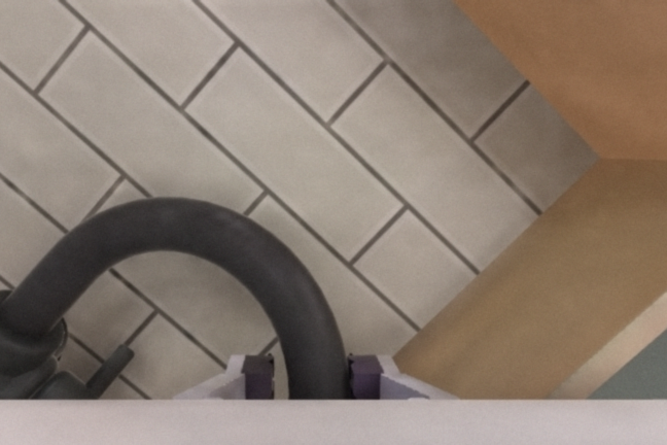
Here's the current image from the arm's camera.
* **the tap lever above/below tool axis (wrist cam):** down: 1.2 cm
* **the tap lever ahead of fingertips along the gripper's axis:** 1.9 cm
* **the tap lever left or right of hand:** left
